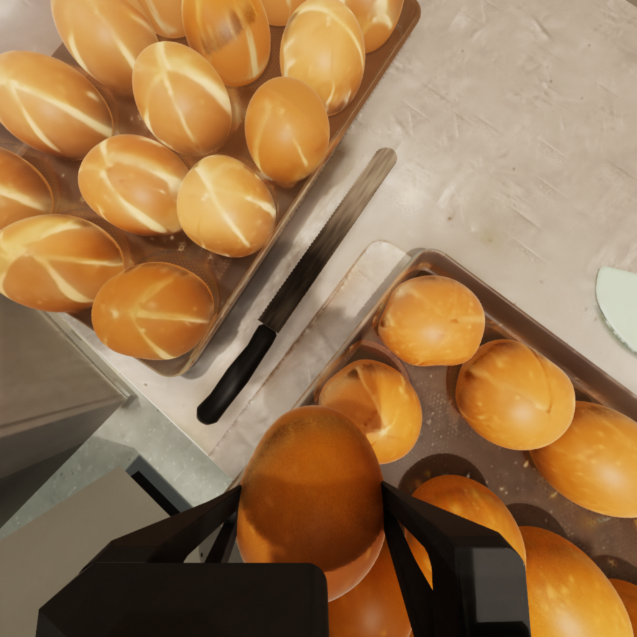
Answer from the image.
<question>What's the length of the vector from pixel column 367, row 22 to the scored orange bun at column 509, row 392?</question>
<answer>444 mm.</answer>
<question>Give me the range from the camera to the scored orange bun at column 509, row 392.</question>
<answer>185 mm.</answer>
<question>Which of the two, pixel column 367, row 22 or pixel column 380, row 614, is further from the camera?</question>
<answer>Pixel column 367, row 22.</answer>
<question>Please determine how far apart pixel column 484, row 351 and pixel column 354, row 11 are.</question>
<answer>419 mm.</answer>
<question>By how much does the camera's distance to pixel column 354, row 11 exceed its distance to pixel column 132, row 348?</question>
<answer>50 mm.</answer>
<question>Report the depth value at pixel column 91, row 114.</question>
<answer>244 mm.</answer>
<question>Please tell me the depth of pixel column 277, row 198 as seen from the camera.</question>
<answer>269 mm.</answer>
